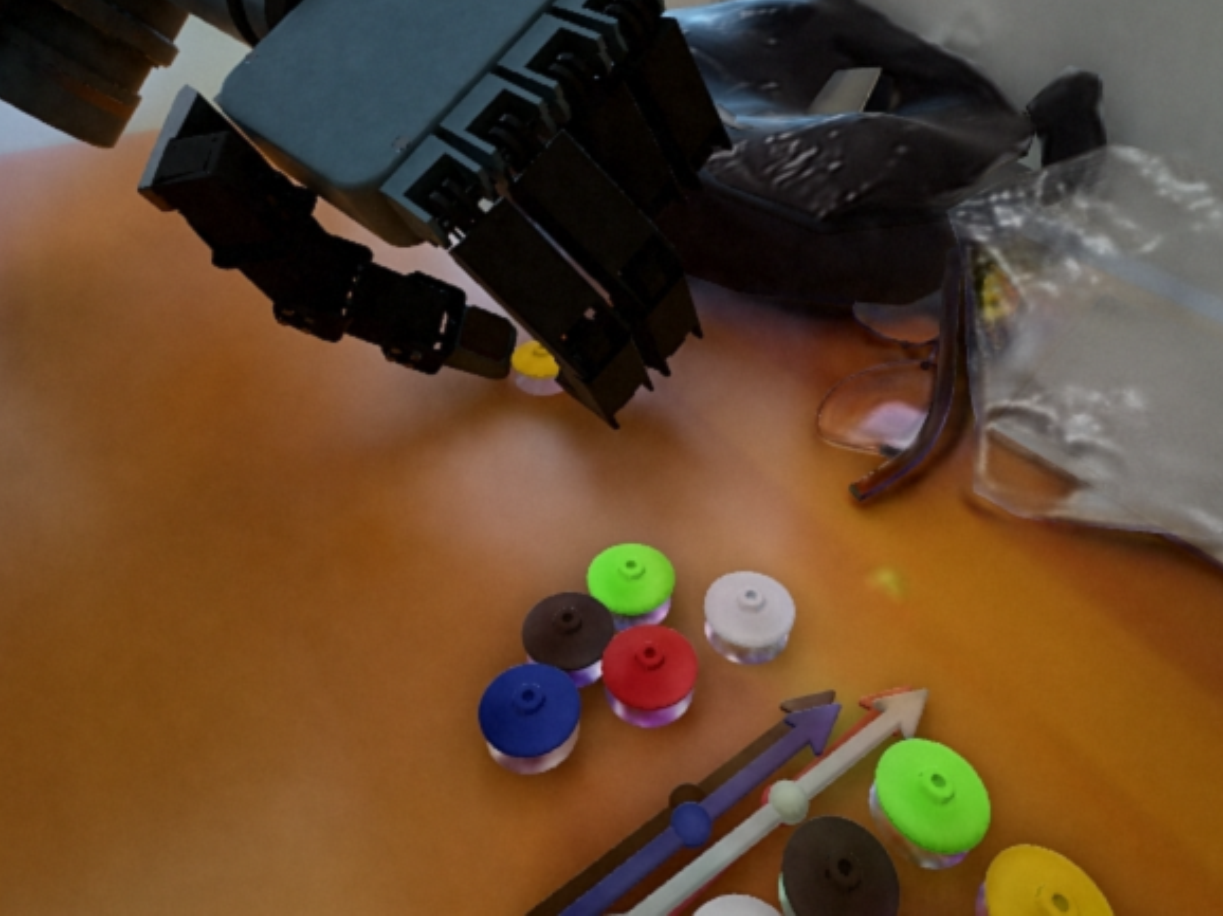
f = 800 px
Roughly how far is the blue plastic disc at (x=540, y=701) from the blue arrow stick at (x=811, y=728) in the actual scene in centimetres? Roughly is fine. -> That's roughly 7 centimeters.
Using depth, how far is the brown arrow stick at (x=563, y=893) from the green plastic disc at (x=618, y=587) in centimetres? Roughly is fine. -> It's about 7 centimeters.
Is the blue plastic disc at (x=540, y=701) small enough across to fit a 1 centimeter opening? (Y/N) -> N
